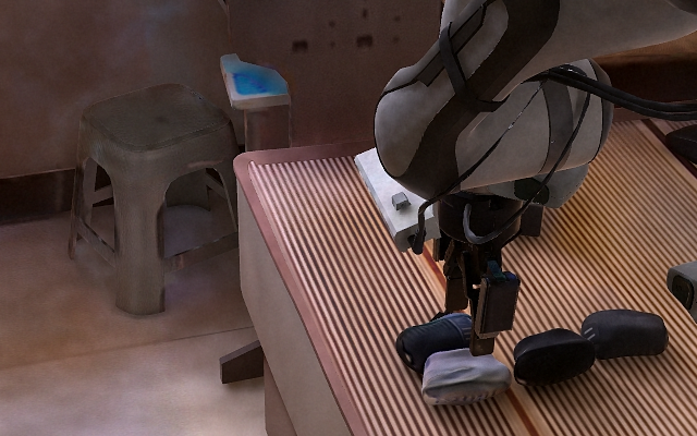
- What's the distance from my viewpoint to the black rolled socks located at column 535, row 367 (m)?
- 1.21m.
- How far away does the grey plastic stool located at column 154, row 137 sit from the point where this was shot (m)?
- 2.01m.
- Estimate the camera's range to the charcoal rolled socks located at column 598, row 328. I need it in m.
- 1.26m.
